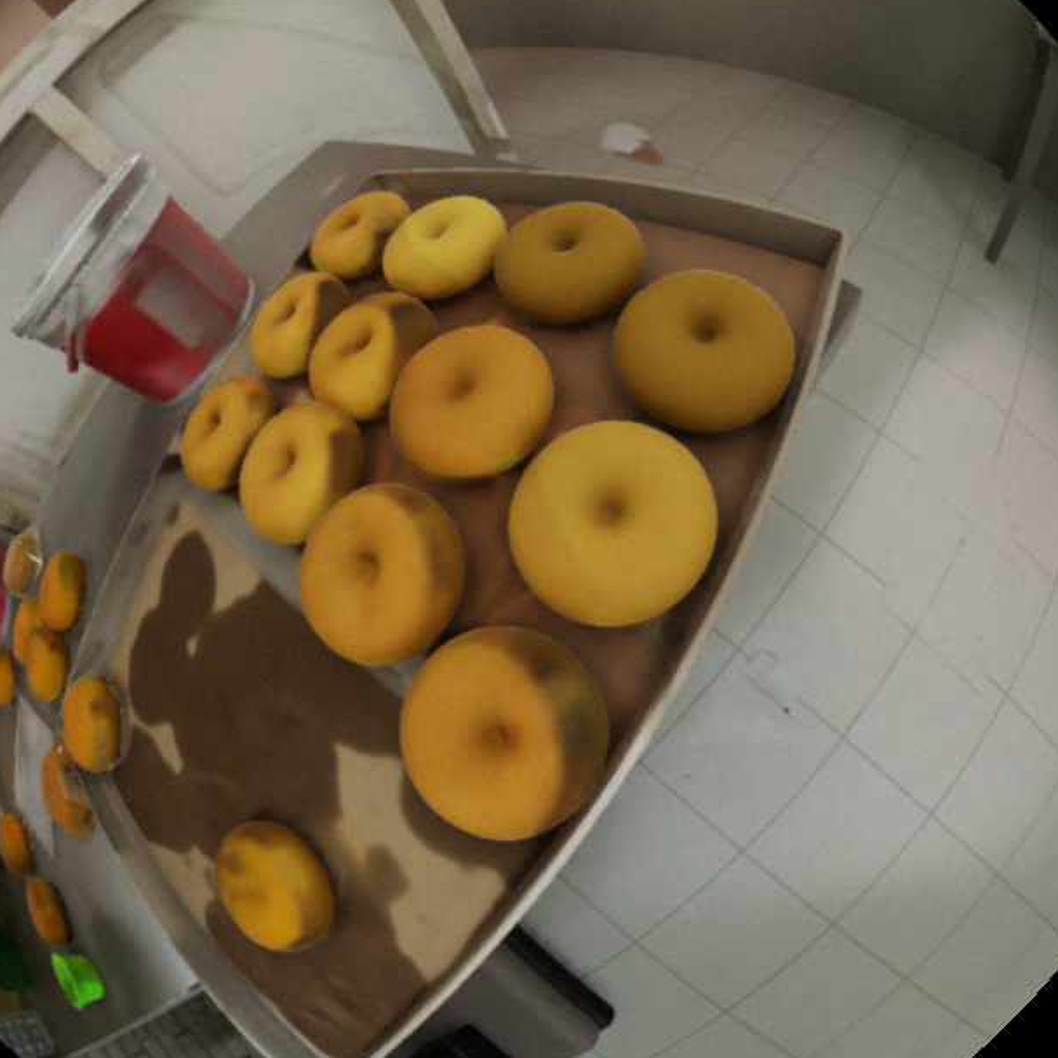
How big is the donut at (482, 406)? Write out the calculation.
True size: about 8.5 cm
Edges: (410, 466), (532, 344)
Size in the image = sqrt((532 - 410)^2 + (466 - 344)^2) = 173 px
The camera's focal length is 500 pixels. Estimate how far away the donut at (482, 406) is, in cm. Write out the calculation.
Depth = focal length * true size / size in the image = 500 * 8.5 / 173 = 24.6 cm
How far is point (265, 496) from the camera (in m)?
0.27
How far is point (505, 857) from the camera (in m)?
0.19
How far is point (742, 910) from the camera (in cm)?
65.7
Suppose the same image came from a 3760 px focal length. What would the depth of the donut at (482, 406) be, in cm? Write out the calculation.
Depth = focal length * true size / size in the image = 3760 * 8.5 / 173 = 184.7 cm
